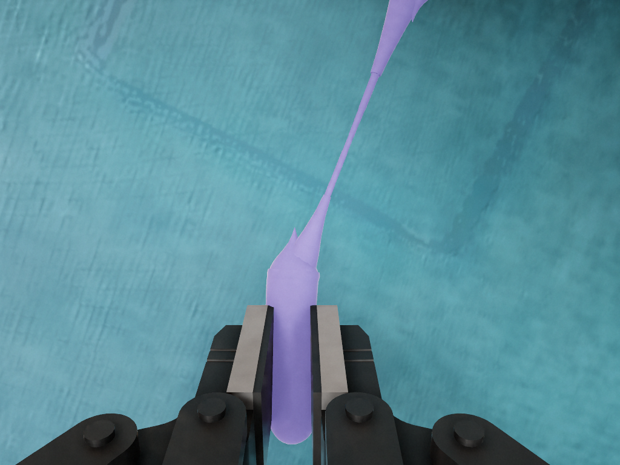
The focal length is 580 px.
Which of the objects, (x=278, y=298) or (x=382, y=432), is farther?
(x=278, y=298)

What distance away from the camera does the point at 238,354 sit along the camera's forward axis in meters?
0.122

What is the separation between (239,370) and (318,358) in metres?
0.017

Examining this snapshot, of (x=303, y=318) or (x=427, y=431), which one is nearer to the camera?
(x=427, y=431)

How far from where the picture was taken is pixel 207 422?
0.101 meters

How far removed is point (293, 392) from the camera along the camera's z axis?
13.5cm

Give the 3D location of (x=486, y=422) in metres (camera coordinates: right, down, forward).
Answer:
(0.031, 0.033, 0.101)

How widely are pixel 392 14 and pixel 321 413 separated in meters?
0.098

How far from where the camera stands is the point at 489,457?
0.093 m

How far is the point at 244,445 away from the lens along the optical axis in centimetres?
10.0

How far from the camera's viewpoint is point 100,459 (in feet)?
0.303

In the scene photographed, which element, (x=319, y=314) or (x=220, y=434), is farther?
(x=319, y=314)

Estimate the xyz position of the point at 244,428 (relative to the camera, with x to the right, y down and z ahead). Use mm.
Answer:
(-11, 34, 100)

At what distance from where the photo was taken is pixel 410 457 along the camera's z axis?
0.327 ft

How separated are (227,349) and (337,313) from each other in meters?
0.027

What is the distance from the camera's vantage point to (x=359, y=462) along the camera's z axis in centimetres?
9.2

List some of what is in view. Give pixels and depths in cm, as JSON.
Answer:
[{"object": "purple strip", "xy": [311, 244], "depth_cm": 14.4}]
